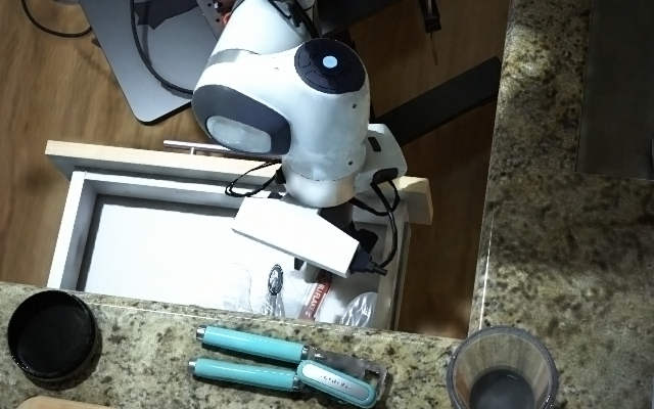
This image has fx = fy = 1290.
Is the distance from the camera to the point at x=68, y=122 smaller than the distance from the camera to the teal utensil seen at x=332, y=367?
no
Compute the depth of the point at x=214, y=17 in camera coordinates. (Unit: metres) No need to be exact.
1.7 meters
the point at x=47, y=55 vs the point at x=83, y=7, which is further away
the point at x=47, y=55
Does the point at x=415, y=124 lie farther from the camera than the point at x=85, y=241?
yes
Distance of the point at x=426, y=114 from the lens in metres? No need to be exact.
2.3 meters
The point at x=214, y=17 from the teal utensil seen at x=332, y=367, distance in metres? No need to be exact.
0.5 meters
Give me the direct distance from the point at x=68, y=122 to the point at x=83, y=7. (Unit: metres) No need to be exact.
0.8 meters
